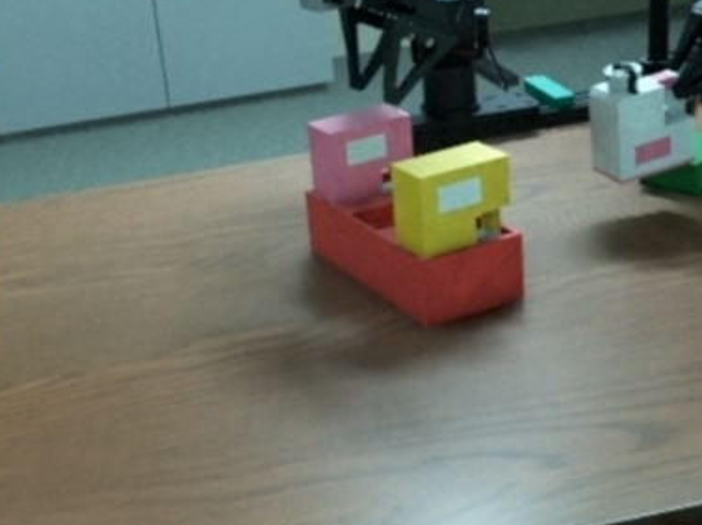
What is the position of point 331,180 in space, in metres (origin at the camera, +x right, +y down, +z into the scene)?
(-0.018, -0.075, 1.143)

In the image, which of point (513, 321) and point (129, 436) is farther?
point (513, 321)

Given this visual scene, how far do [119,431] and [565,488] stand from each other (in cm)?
32.6

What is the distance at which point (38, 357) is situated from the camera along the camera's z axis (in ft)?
3.42

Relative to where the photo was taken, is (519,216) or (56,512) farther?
(519,216)

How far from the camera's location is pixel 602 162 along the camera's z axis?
1196mm

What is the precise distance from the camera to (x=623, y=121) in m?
1.15

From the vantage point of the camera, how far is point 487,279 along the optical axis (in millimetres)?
1047

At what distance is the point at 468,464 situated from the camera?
0.84 meters

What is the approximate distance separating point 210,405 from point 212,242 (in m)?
0.33

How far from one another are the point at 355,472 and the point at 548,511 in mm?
133

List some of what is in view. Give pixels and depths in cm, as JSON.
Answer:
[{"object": "yellow box", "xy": [463, 180], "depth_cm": 101.3}, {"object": "crate", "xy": [370, 253], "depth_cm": 109.4}, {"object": "white container", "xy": [630, 140], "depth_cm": 116.4}]

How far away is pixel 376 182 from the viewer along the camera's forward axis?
1.16 metres

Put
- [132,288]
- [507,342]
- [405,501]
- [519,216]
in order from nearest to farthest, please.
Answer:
[405,501] → [507,342] → [132,288] → [519,216]

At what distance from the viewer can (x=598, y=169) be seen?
1.21 meters

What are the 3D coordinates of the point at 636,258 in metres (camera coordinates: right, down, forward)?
(0.252, -0.003, 1.128)

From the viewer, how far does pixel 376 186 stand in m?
1.16

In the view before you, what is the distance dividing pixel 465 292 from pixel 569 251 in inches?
6.25
